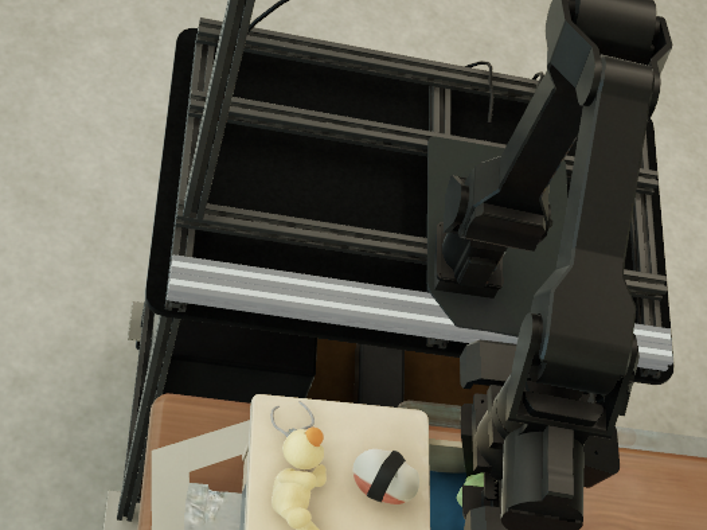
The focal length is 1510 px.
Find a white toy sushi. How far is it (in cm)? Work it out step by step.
Pixel: (382, 486)
Endpoints: (353, 476), (419, 476)
Span in pixels = 419 - 353 = 66 px
Physical span ~ 5.2 cm
Distance from the camera = focal length * physical span / span in pixels = 1510 * 5.2 / 66 = 119.0 cm
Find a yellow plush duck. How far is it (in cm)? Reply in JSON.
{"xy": [296, 487], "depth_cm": 117.7}
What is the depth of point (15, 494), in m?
1.936
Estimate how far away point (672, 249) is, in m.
2.438
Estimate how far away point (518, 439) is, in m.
1.052
